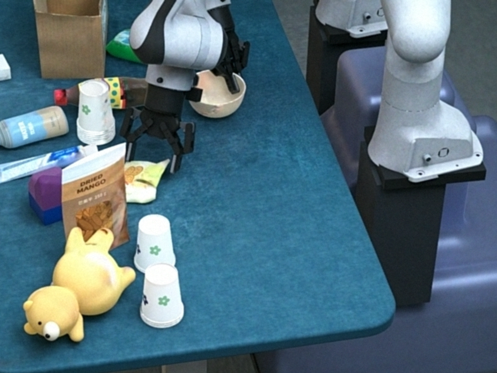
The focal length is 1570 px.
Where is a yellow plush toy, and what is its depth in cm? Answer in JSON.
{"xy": [59, 309], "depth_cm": 264.5}
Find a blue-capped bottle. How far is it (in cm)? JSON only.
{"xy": [35, 131], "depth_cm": 310.1}
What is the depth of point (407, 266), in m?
3.21
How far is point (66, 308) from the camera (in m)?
2.65
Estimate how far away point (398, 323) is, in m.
3.33
